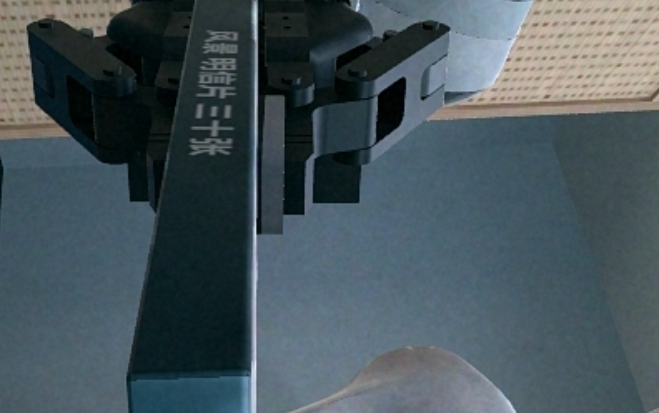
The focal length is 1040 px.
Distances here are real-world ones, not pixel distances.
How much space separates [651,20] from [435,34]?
123.4 cm

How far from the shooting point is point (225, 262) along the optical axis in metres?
0.115

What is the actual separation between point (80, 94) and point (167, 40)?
0.099 feet

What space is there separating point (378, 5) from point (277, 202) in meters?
0.239

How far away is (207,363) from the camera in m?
0.098

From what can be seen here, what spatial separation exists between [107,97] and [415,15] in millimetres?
213

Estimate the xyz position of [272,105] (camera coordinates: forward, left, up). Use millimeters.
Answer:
(259, 14, 25)

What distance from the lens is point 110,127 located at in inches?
10.81

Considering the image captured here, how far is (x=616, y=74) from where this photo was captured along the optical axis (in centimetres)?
161.0

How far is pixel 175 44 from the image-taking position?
285 mm

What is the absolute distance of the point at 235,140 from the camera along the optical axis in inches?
5.64

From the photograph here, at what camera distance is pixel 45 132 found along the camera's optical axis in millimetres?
1570

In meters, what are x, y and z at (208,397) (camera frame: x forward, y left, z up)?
(0.098, 0.011, -0.018)

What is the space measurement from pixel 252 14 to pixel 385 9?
27.2 centimetres

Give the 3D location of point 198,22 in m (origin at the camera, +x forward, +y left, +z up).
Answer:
(0.187, 0.024, 0.033)

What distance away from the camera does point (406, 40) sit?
0.998 ft

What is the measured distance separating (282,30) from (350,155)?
0.042 meters

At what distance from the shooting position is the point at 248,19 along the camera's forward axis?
0.190 meters
